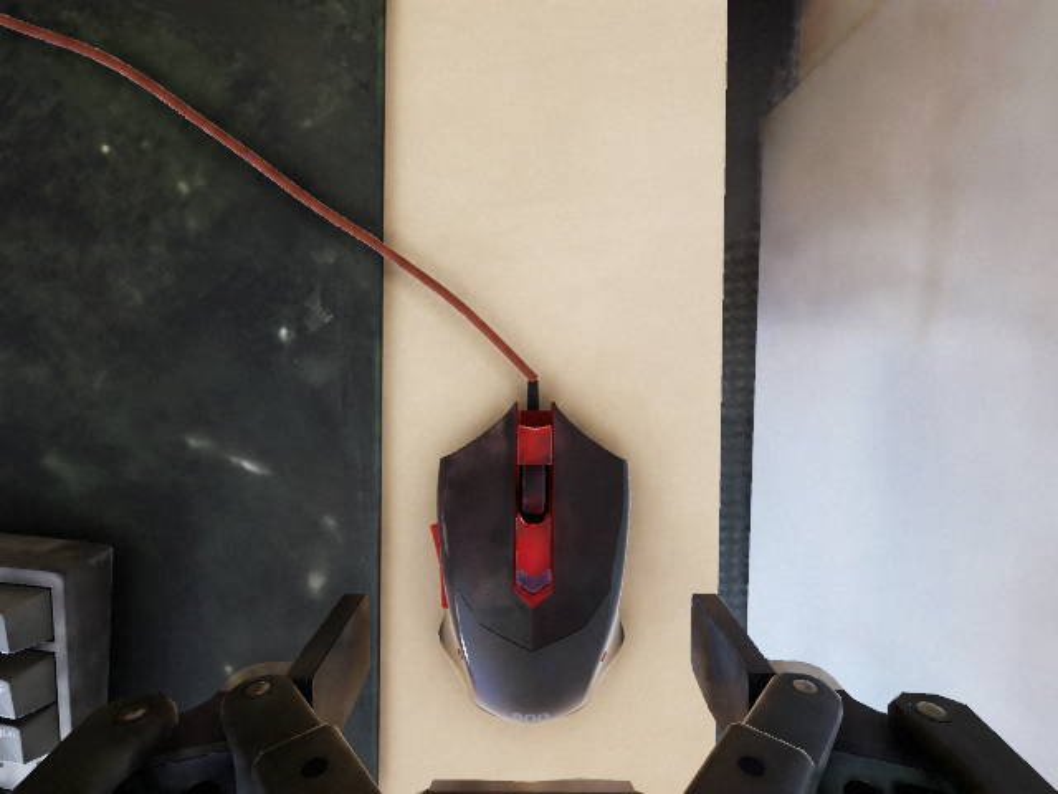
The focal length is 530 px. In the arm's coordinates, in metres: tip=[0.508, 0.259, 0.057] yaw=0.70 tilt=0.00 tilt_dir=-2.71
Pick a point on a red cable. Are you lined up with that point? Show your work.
Red cable: pixel (10, 23)
Going straight down, the gripper lands at: (531, 581)
Gap right in the picture ≈ -0.176 m
Gap up in the picture ≈ 0.182 m
Picture right, in the arm's axes = (cos(yaw), sin(yaw)) = (cos(0.70), sin(0.70)) = (0.765, 0.644)
Picture up, in the arm's axes = (-sin(yaw), cos(yaw)) = (-0.644, 0.765)
Move = gap right × picture right + gap up × picture up = -0.176 × (0.765, 0.644) + 0.182 × (-0.644, 0.765) = (-0.252, 0.026) m
New position = tip + move = (0.508, 0.259) + (-0.252, 0.026) = (0.256, 0.285) m
Distance to move = √((-0.252)² + 0.026²) = 0.253 m
Lined up (within 0.02 m)? 0.253 ≥ 0.02, so no
